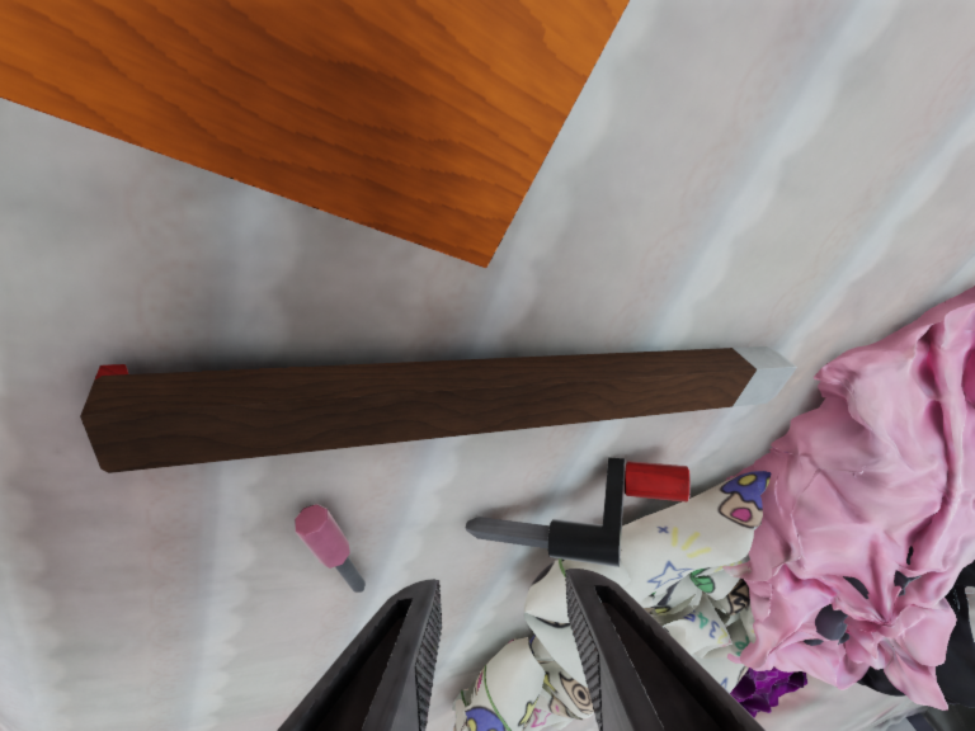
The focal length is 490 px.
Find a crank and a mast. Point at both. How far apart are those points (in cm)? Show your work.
Crank: at (579, 545), depth ~ 21.9 cm
Mast: at (234, 411), depth ~ 13.5 cm
Offset across the image ~ 13.0 cm
Depth offset = 21.9 - 13.5 = 8.4 cm
Distance = sqrt(offset across the image**2 + depth offset**2) = sqrt(13.0**2 + 8.4**2) = 15.5 cm
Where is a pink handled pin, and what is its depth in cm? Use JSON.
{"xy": [326, 536], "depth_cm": 19.5}
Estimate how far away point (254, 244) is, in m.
0.132
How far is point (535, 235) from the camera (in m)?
0.156
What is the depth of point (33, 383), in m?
0.139
